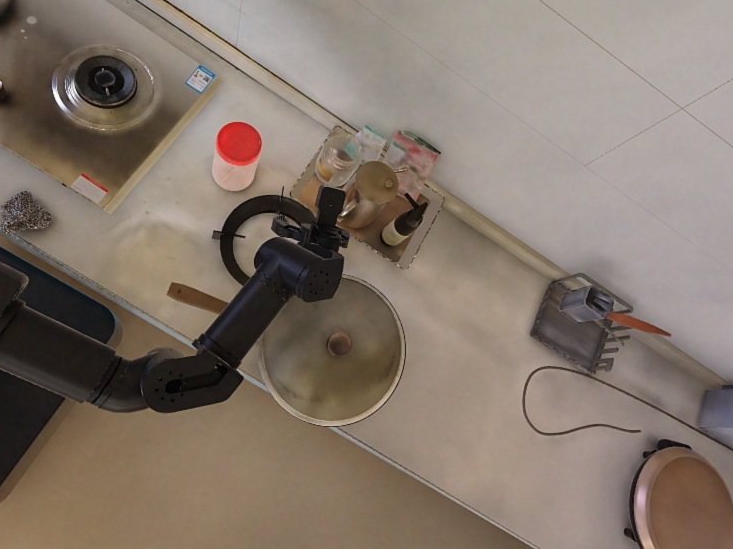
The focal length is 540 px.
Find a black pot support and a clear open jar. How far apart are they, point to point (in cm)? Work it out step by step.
Black pot support: pixel (288, 207), depth: about 132.3 cm
Clear open jar: pixel (338, 151), depth: about 140.6 cm
Gap across the image: about 18.7 cm
Depth gap = 140.6 - 132.3 = 8.3 cm
Total distance = sqrt(gap across the image^2 + depth gap^2) = sqrt(18.7^2 + 8.3^2) = 20.5 cm
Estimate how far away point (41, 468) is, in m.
1.658
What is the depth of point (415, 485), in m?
2.017
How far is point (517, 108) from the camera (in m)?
1.091
